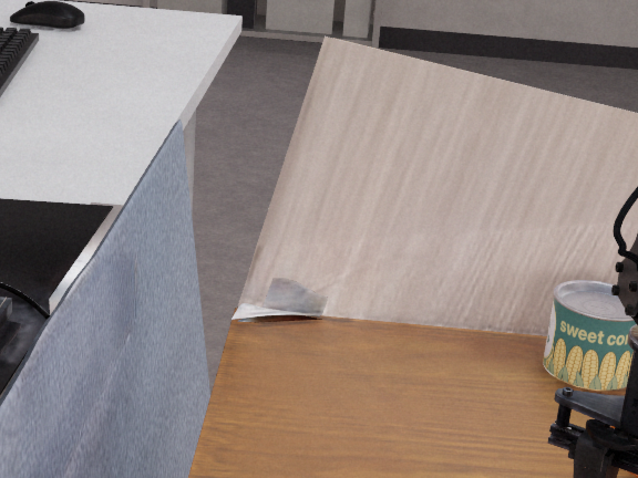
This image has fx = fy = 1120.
Report the depth difference of the computer mouse at (49,11) with respect to pixel (116,92). In feet, please. Round it. From the camera, the computer mouse at (49,11) is more distant than pixel (116,92) by 1ft.
Length of the straight line joining pixel (2,195) and pixel (119,12), in feet? Round it. The distance of pixel (2,195) from pixel (119,12) is about 3ft.
Would you say pixel (17,6) sits under 8ft away from the camera? True or false? true
Report the point-to-point distance between pixel (17,6) and pixel (45,260). In feet, please. Round it. The distance of pixel (17,6) from pixel (45,260) is about 4ft.
what depth is pixel (45,260) at
In feet, please. Round it. In this image, the depth of pixel (45,260) is roughly 3ft.
Would you say pixel (34,18) is behind pixel (2,195), depth-wise, from the camera's view? True or false? true
